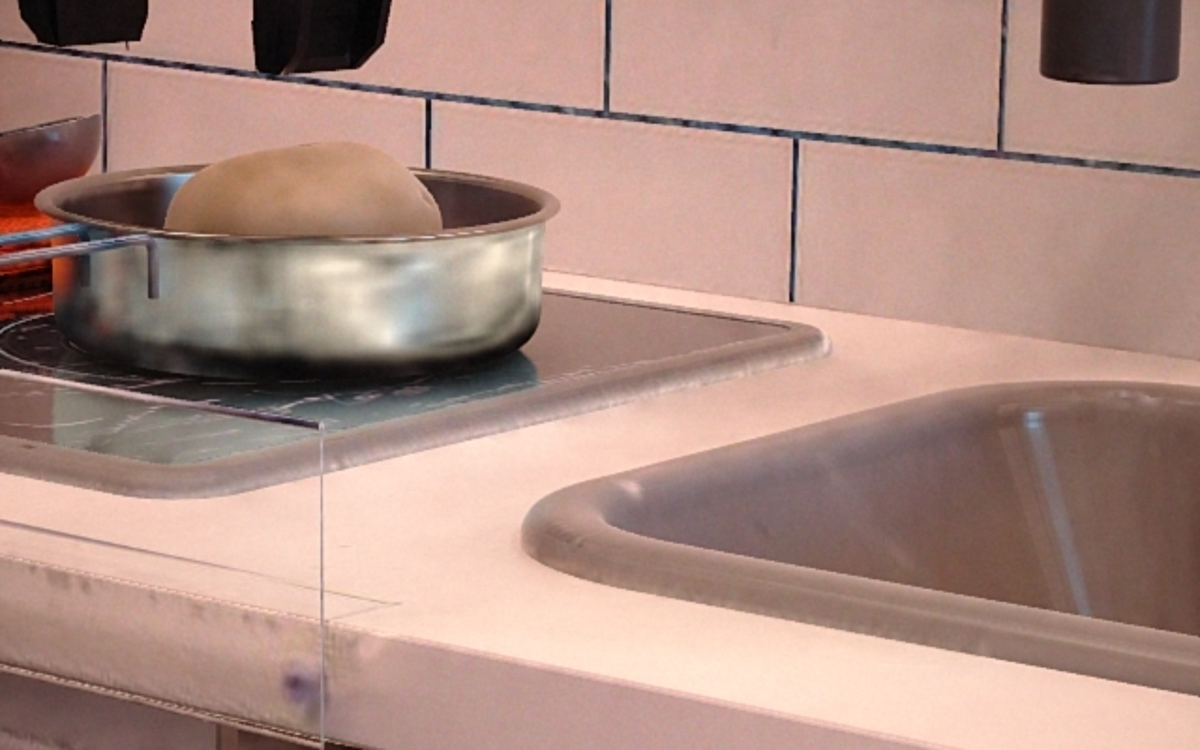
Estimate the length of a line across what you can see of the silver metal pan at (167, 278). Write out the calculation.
Real size: about 9.1 cm
Edges: (52, 268), (541, 277)
Size in the image = sqrt((541 - 52)^2 + (277 - 268)^2) = 489 px
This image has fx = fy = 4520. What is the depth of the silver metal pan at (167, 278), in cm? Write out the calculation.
Distance from the camera = focal length * real size / size in the image = 4520 * 9.1 / 489 = 84.1 cm
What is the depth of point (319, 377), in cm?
82.2
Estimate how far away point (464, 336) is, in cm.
83.0
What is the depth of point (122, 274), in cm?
82.6
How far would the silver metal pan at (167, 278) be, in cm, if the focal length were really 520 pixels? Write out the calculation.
Distance from the camera = focal length * real size / size in the image = 520 * 9.1 / 489 = 9.7 cm
